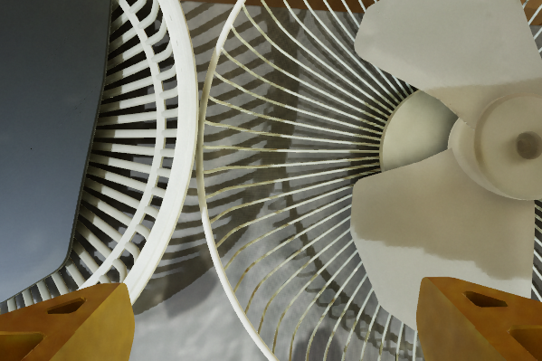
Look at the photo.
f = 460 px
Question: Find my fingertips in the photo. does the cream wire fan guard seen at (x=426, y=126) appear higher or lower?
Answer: In the photo, the cream wire fan guard seen at (x=426, y=126) appears higher than the fingertips.

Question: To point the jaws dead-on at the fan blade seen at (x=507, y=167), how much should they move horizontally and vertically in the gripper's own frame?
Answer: It's 4.0 inches to the right and 1.0 inches down.

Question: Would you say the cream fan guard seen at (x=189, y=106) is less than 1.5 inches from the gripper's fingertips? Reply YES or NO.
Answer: NO

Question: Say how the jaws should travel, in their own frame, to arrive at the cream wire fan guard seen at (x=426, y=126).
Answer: The hand-frame displacement from the fingertips to the cream wire fan guard seen at (x=426, y=126) is 3.1 inches to the right, 1.0 inches down and 5.4 inches forward.

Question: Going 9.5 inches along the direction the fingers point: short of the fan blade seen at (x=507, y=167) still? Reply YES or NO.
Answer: NO

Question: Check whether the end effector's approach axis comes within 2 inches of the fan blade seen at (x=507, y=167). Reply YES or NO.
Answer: NO

